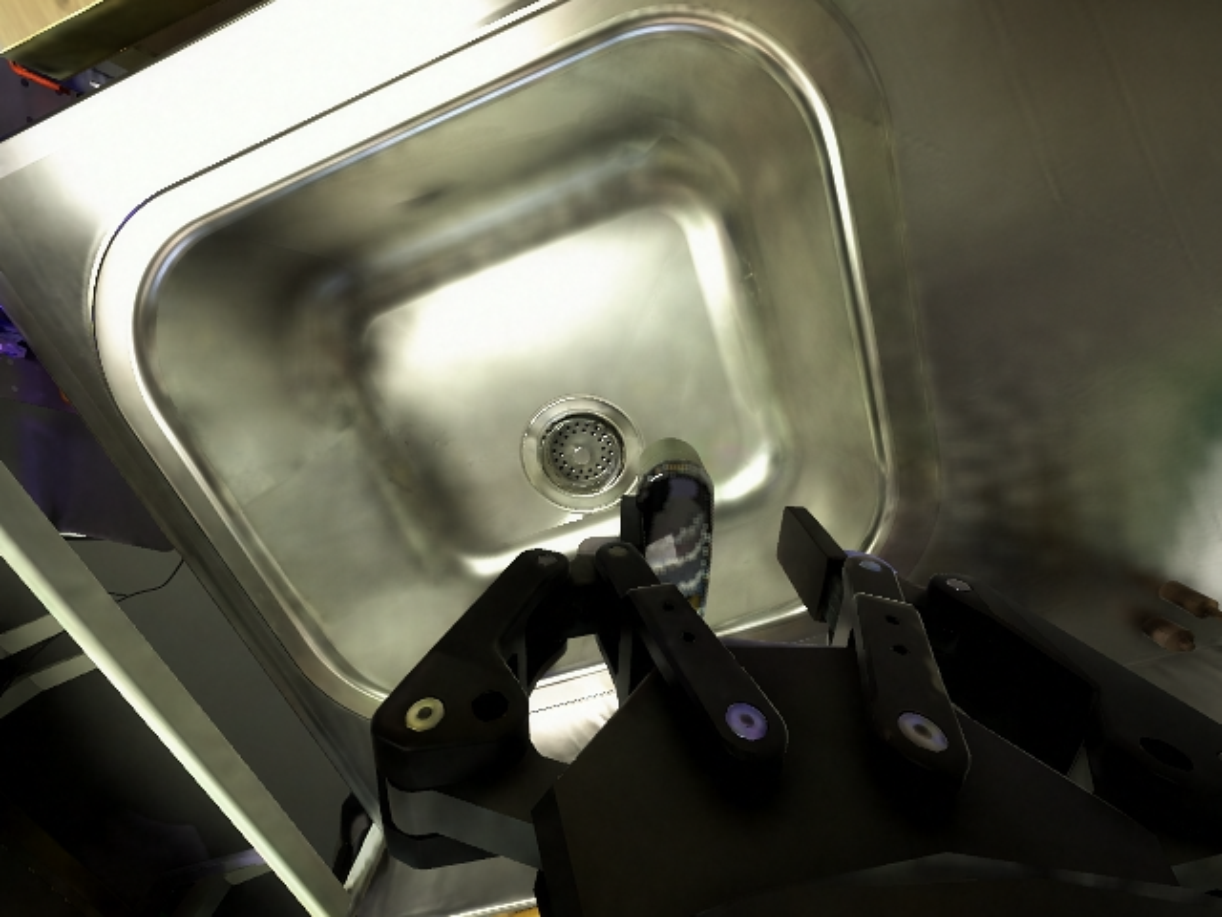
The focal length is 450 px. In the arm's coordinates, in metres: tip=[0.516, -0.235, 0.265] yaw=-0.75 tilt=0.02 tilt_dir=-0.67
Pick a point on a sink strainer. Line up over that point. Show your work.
Sink strainer: at (581, 449)
Spot straight below the gripper: (655, 395)
Gap right in the picture ≈ -0.067 m
Gap up in the picture ≈ -0.060 m
Picture right, in the arm's axes = (cos(yaw), sin(yaw)) = (cos(-0.75), sin(-0.75)) = (0.732, -0.682)
Picture up, in the arm's axes = (-sin(yaw), cos(yaw)) = (0.682, 0.732)
Move = gap right × picture right + gap up × picture up = -0.067 × (0.732, -0.682) + (-0.060) × (0.682, 0.732) = (-0.090, 0.002) m
Goal = tip + move = (0.516, -0.235) + (-0.090, 0.002) = (0.426, -0.233) m
Length of the move = √((-0.090)² + 0.002²) = 0.090 m
Lined up to begin with (within 0.02 m)? 0.090 ≥ 0.02, so no
